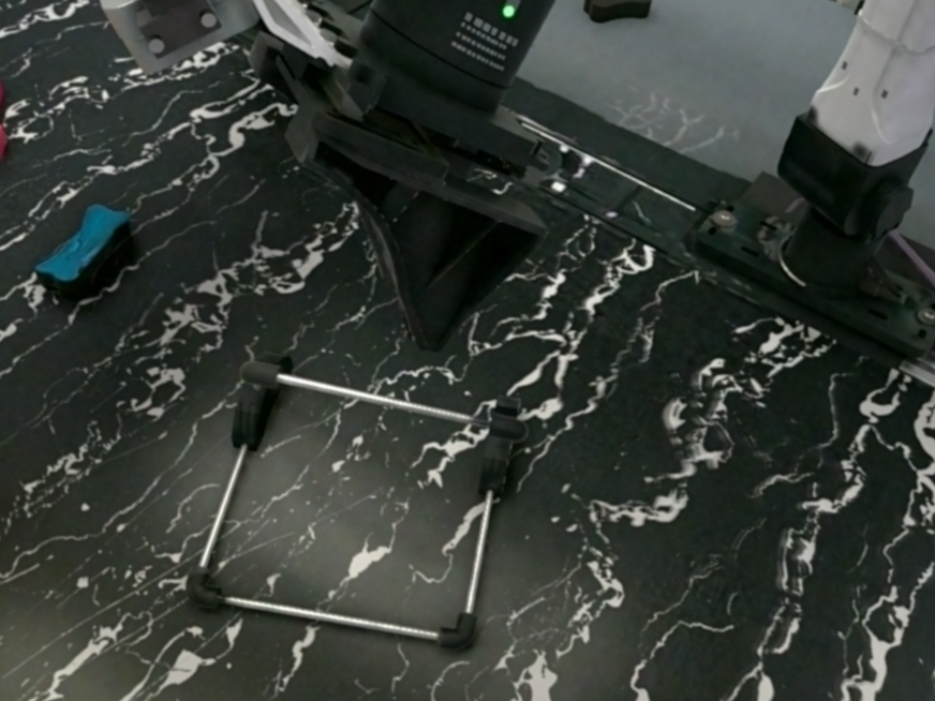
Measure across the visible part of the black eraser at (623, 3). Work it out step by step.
Real size ≈ 7.3 cm
Endpoints: (583, 7), (651, 1)
Apparent size = √((651 - 583)² + (7 - 1)²) = 68 px
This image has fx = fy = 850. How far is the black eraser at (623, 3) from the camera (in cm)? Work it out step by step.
Distance from the camera = focal length × real size / apparent size = 850 × 7.3 / 68 = 91.2 cm
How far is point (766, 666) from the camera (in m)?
0.486
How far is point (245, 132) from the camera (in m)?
0.733
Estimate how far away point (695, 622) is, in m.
0.498
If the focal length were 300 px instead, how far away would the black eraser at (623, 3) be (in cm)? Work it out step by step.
Distance from the camera = focal length × real size / apparent size = 300 × 7.3 / 68 = 32.2 cm
